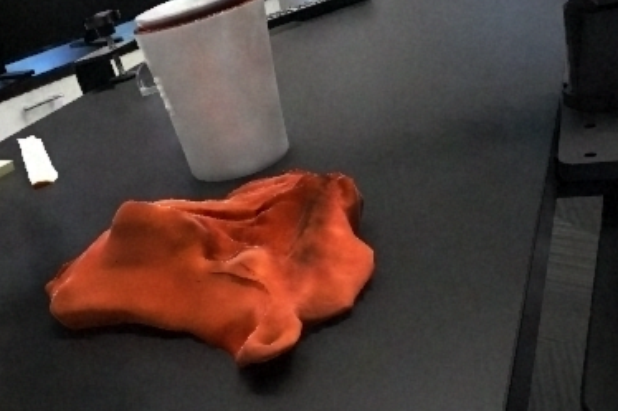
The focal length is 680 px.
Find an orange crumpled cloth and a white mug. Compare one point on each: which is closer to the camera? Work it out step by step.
Orange crumpled cloth: at (235, 301), depth ≈ 29.0 cm
White mug: at (195, 71), depth ≈ 42.8 cm
Depths: 29.0 < 42.8
Answer: orange crumpled cloth
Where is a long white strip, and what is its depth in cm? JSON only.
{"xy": [35, 159], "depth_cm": 64.9}
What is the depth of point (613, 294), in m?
0.297
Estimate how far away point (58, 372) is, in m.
0.304
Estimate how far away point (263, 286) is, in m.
0.288
